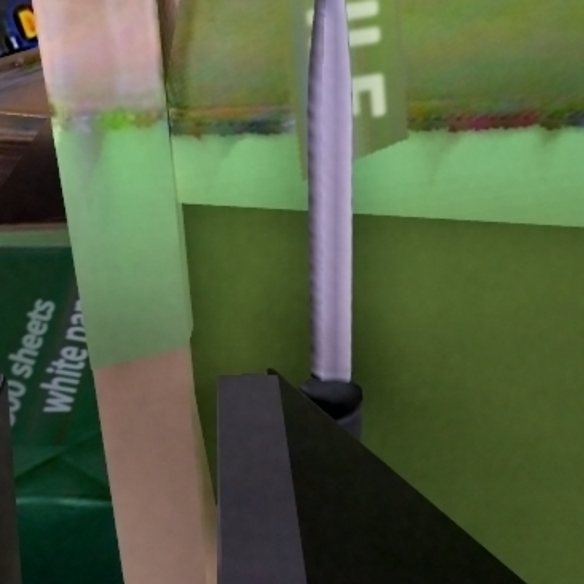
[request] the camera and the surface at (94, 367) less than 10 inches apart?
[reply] yep
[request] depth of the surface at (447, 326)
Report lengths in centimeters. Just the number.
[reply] 17.6
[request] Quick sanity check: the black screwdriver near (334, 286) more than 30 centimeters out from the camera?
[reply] nope
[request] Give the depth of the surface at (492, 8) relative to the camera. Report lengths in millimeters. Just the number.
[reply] 142
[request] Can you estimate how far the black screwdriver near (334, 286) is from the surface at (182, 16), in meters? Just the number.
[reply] 0.048
